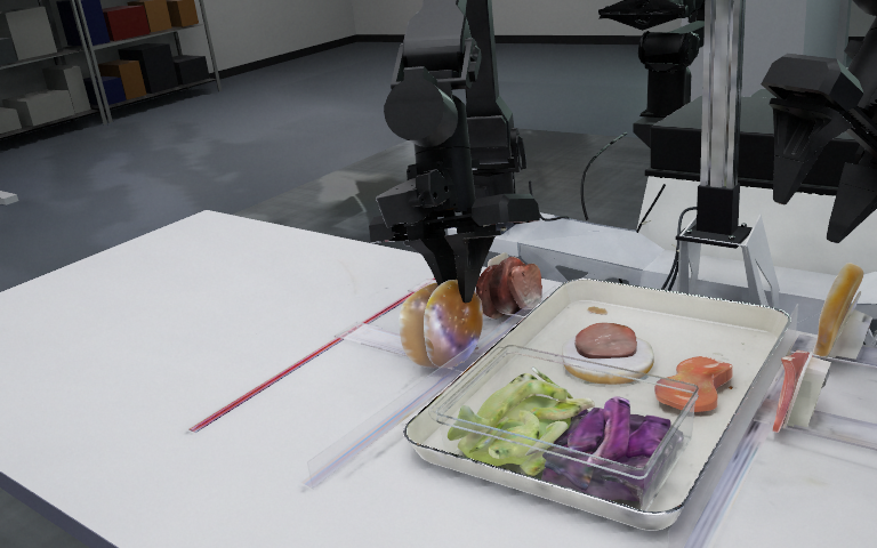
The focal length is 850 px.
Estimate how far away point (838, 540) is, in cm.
61.7
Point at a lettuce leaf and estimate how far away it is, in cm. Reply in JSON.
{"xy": [509, 392], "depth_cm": 77.8}
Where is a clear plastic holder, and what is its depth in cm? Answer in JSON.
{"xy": [726, 445], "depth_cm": 69.5}
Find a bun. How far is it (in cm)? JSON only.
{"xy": [842, 289], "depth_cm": 79.1}
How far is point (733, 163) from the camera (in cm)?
102.1
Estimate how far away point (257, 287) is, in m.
1.154
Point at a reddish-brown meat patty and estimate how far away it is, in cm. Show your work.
Position in the image: (601, 333)
Opposite edges: (574, 340), (636, 340)
Size in the image = 636 - 574 = 62 px
Actual size ≈ 6.3 cm
Distance = focal length * actual size / size in the image = 850 * 6.3 / 62 = 86.4 cm
